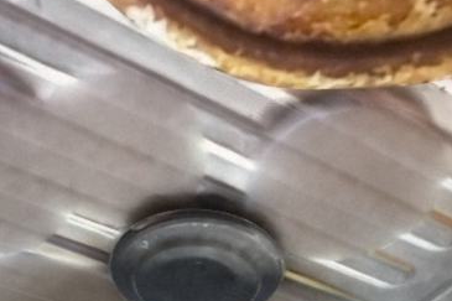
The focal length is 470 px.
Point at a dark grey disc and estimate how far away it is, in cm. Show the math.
Pixel: (238, 253)
Endpoints: (110, 267), (283, 267)
Size in the image = 283 − 110 = 173 px
True size ≈ 8.7 cm
Depth = focal length × true size / size in the image = 470 × 8.7 / 173 = 23.6 cm
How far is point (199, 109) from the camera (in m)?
0.19
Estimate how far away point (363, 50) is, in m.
0.17
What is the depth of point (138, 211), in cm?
22.8
